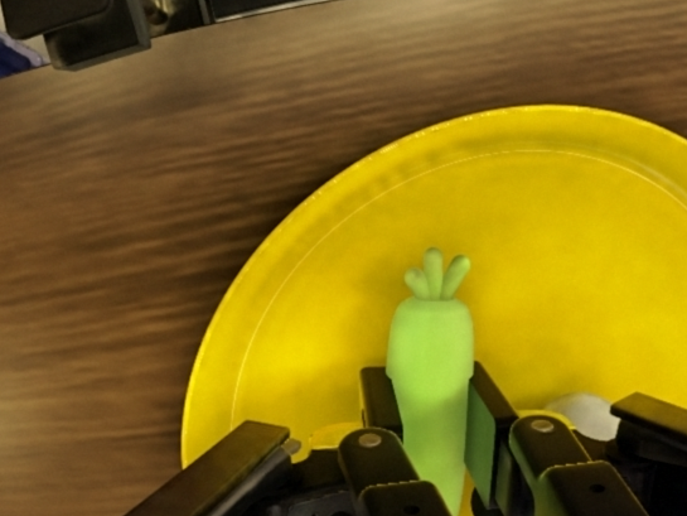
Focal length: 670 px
Along the camera's viewing axis, the spot at pixel (652,72) is 168 mm out.
The spot at pixel (193,230) sits 170 mm from the camera.
From the viewpoint of this photo, the spot at pixel (19,289) is 171 mm away.
In camera coordinates, the spot at pixel (397,1) has a depth of 160 mm.
The depth of the spot at pixel (172,448) is 185 mm.
The spot at pixel (523,120) appears at a camera distance of 152 mm.
Judging by eye, the spot at pixel (44,398) is 179 mm from the camera.
